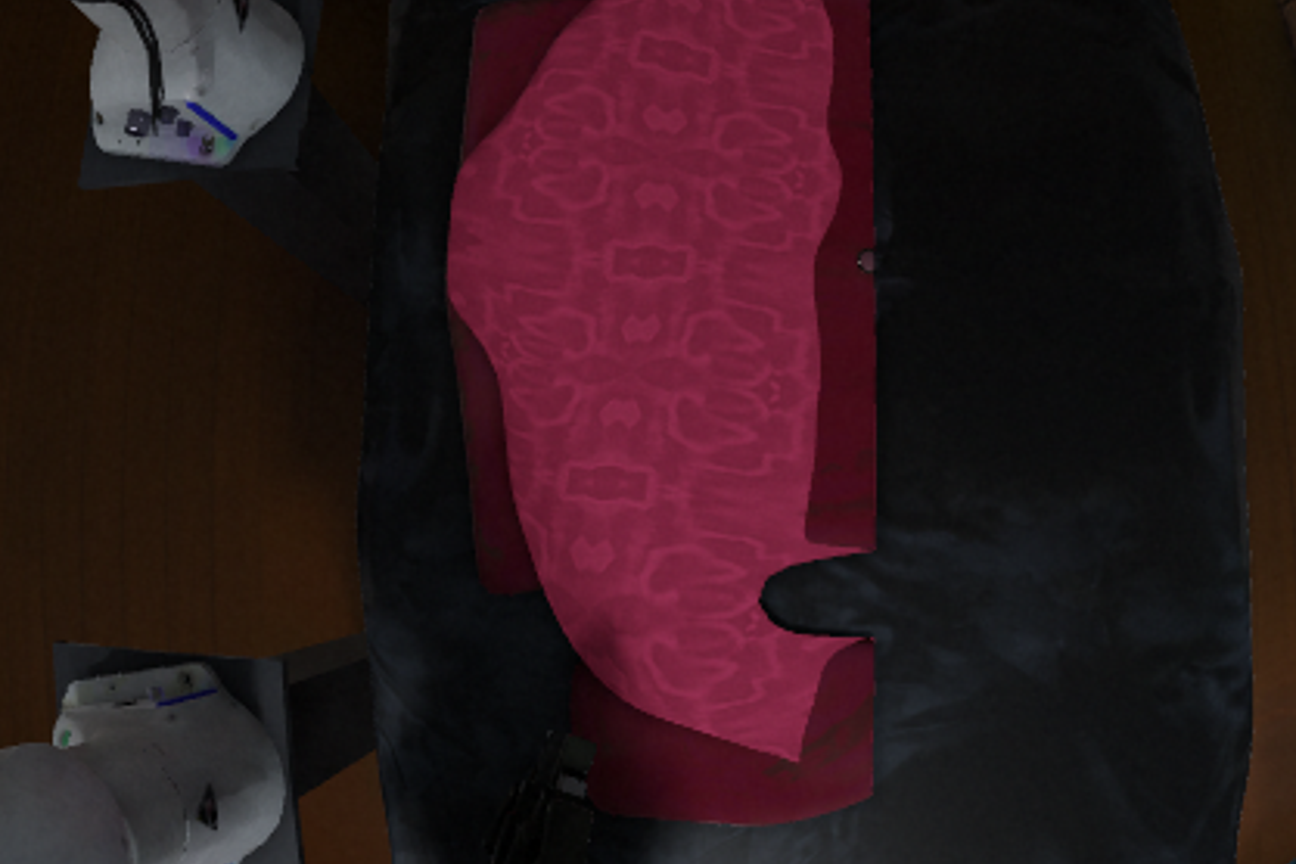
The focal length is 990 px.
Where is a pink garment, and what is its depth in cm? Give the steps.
Position in the image: (719, 259)
Edges: (451, 339), (873, 333)
Span in pixels = sqrt((873 - 451)^2 + (339 - 333)^2) = 422 px
Actual span: about 33.3 cm
Depth = focal length * actual span / span in pixels = 990 * 33.3 / 422 = 78.1 cm
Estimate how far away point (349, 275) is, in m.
1.267
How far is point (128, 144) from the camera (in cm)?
75.1
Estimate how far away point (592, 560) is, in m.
0.722
